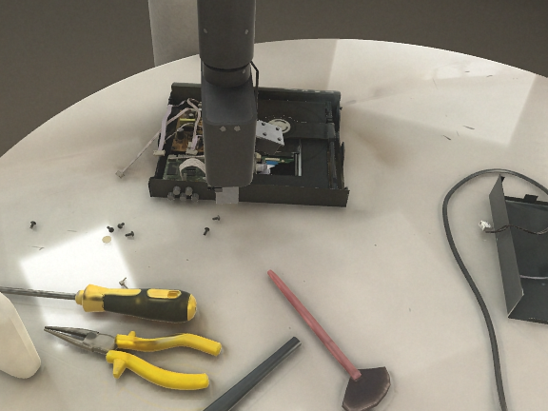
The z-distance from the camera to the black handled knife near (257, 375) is 51.5 centimetres.
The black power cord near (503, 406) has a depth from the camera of 51.3 centimetres.
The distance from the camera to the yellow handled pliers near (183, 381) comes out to 50.1 centimetres.
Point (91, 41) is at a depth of 229.4 centimetres.
